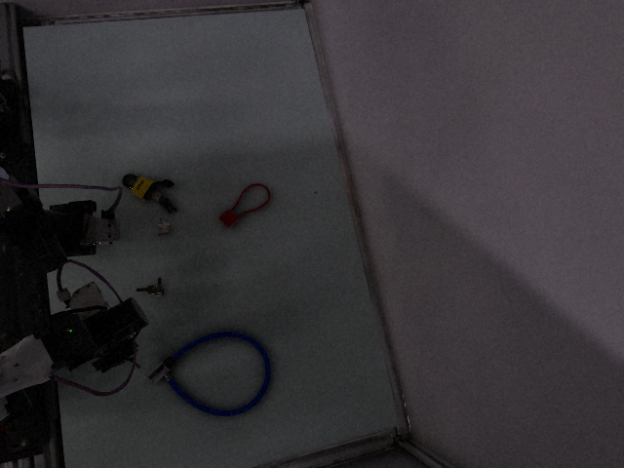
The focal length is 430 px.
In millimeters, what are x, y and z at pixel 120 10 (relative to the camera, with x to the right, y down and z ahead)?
(-507, -593, 1135)

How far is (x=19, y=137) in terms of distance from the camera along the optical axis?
0.969 meters

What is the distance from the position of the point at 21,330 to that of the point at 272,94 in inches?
30.87

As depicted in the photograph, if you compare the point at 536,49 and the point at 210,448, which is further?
the point at 210,448

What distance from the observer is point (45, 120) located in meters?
0.998

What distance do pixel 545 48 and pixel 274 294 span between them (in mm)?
731

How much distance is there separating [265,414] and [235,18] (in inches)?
39.13

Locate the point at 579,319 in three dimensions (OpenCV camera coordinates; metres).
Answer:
(0.278, 0.089, 0.445)

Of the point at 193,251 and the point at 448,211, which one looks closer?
the point at 448,211

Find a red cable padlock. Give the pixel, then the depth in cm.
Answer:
[226, 216], 99.8 cm

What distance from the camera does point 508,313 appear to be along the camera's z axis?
1.841ft

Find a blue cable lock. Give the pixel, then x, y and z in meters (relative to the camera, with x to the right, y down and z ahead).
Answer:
(169,362), at (-0.303, 0.272, 0.908)

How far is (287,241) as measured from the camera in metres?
1.029

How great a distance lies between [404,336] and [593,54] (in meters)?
0.684

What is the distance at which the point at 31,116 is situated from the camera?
0.995m

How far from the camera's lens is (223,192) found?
1.030 metres

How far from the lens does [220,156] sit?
1048mm

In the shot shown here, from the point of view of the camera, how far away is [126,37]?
1.074 metres

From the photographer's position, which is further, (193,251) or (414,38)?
(193,251)
